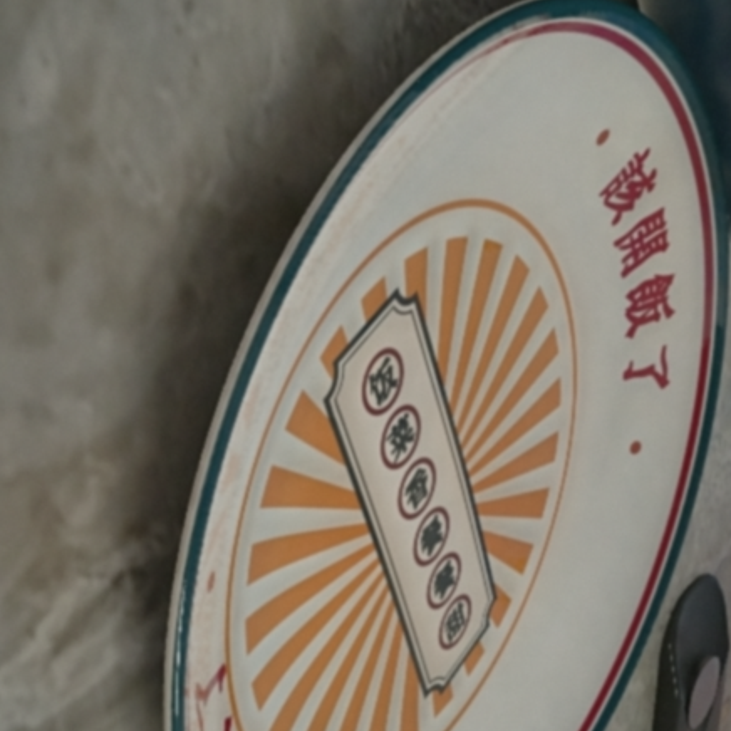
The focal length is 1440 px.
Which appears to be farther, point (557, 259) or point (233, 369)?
point (557, 259)

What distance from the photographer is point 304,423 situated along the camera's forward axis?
0.735 feet

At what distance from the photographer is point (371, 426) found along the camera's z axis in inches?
9.45

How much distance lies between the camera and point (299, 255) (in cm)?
18.9

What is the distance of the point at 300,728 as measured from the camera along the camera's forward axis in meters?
0.244

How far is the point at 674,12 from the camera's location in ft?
0.875

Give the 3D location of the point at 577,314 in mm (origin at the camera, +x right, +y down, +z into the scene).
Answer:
(43, -10, 293)

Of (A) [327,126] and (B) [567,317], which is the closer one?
(A) [327,126]

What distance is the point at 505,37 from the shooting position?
222 mm

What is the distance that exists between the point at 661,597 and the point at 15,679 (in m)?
0.180

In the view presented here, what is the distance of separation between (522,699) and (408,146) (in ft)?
0.464

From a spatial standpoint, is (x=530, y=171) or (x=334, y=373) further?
(x=530, y=171)

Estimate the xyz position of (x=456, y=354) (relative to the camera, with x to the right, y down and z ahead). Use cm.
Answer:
(1.6, -0.2, 25.7)

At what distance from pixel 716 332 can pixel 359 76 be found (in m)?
0.128

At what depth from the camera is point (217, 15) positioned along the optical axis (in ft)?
0.647

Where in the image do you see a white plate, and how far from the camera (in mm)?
[413, 399], 248 mm

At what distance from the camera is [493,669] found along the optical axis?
0.986 ft

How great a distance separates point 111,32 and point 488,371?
110 mm
